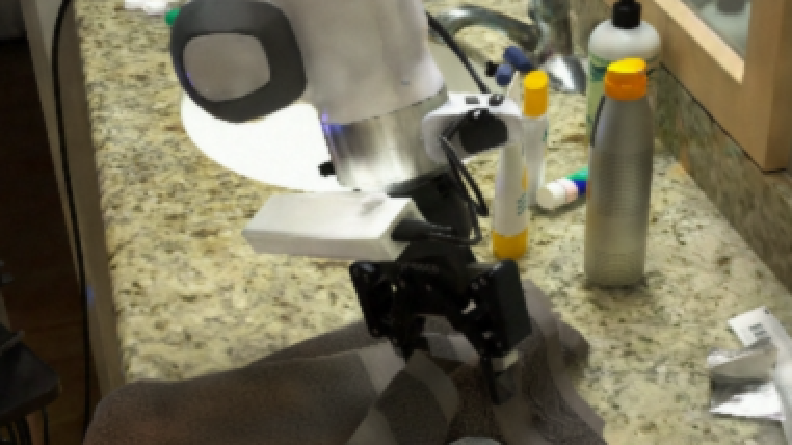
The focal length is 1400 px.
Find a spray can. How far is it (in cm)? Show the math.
Position in the image: (620, 181)
Edges: (613, 286), (626, 58)
Size in the image = √((626 - 613)² + (286 - 58)²) = 228 px
Actual size ≈ 19.5 cm
Depth = focal length × actual size / size in the image = 1400 × 19.5 / 228 = 119.7 cm
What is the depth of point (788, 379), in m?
1.060
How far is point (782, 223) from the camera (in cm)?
115.6
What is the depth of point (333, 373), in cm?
107.1
